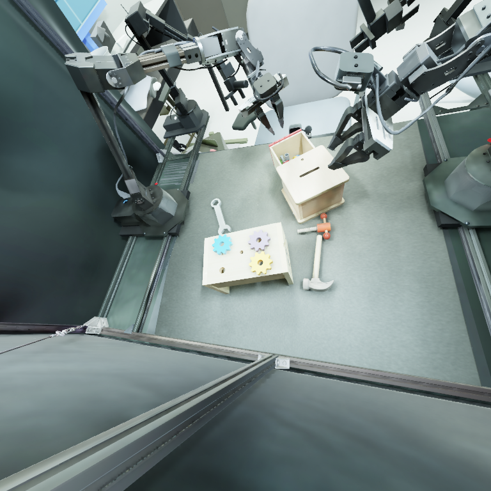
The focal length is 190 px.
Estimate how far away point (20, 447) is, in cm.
12.1
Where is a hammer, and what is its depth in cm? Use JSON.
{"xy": [322, 286], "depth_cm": 48.0}
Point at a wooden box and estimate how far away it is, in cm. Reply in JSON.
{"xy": [318, 194], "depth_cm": 49.4}
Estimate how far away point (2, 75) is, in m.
0.468
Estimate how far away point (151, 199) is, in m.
0.661
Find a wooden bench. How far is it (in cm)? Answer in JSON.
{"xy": [218, 268], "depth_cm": 46.5}
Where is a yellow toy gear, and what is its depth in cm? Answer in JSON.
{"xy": [255, 264], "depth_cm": 43.3}
